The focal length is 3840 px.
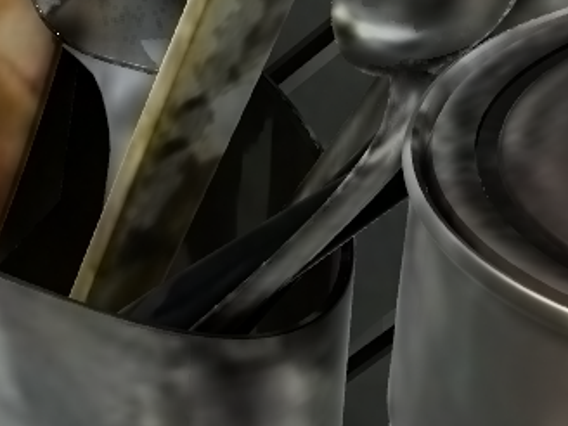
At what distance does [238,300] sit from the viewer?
728mm

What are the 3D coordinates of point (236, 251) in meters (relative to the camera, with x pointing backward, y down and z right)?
(-0.742, 0.008, -0.009)

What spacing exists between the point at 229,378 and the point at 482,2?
0.314ft

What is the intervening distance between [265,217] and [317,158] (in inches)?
1.27

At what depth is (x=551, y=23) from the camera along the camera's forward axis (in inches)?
24.52

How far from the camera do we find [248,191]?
805 millimetres

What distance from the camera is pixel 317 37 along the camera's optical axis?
831 millimetres

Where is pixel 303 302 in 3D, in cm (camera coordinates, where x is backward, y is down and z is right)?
(-79.3, 1.8, 0.4)

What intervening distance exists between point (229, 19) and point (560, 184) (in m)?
0.191

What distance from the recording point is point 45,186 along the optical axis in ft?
2.759

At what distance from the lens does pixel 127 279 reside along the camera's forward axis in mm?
778

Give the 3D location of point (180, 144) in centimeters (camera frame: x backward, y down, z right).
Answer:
(-76.2, -1.4, -2.0)

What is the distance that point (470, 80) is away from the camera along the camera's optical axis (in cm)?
60.3

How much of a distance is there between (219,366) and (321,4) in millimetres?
123

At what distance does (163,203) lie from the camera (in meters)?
0.771

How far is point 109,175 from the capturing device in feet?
2.630
